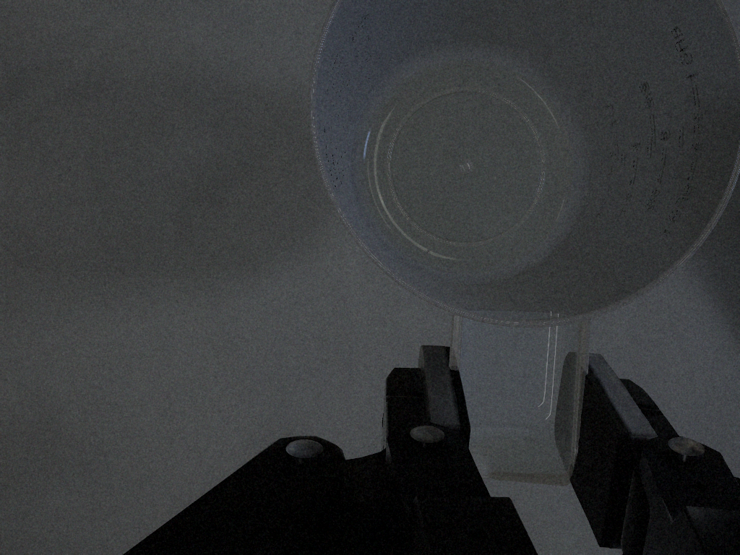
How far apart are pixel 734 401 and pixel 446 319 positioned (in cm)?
10.0

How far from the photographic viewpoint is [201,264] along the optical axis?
0.888ft

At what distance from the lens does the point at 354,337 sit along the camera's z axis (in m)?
0.271

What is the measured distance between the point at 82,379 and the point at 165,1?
131 millimetres

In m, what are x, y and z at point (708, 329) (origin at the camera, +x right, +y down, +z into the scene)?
(0.114, 0.017, 0.270)

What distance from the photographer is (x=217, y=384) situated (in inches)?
10.66

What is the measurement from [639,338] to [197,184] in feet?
0.516

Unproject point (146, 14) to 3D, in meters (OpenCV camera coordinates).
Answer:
(-0.075, -0.089, 0.271)

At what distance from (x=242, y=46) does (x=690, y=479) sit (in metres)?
0.209

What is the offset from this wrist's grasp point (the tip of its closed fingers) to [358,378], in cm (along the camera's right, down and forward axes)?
(-3.1, 1.0, 10.3)

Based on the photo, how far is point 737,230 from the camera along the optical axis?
0.270 meters

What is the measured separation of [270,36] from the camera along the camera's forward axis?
27.1 centimetres

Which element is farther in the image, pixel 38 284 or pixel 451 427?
pixel 38 284

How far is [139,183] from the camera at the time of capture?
0.889 feet

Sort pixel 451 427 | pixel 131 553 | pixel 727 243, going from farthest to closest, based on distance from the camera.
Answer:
pixel 727 243 → pixel 451 427 → pixel 131 553

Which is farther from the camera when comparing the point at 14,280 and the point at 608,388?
the point at 14,280

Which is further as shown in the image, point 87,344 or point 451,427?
point 87,344

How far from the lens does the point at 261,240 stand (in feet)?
0.888

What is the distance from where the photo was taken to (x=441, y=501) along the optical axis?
98 mm

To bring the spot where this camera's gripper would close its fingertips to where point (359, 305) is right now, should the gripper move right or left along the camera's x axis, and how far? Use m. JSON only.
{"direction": "left", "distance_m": 0.031}

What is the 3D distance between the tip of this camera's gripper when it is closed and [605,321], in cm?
11.5

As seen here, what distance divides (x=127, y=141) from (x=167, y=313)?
60 millimetres

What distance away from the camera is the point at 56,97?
0.889ft

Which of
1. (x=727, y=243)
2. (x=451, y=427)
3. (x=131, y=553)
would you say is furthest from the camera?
(x=727, y=243)

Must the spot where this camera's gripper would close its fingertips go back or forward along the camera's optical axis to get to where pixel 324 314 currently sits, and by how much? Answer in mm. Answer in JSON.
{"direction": "forward", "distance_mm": 103}

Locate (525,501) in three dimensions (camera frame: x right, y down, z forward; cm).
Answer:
(5.2, 7.5, 27.0)

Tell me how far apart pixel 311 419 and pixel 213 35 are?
0.134m
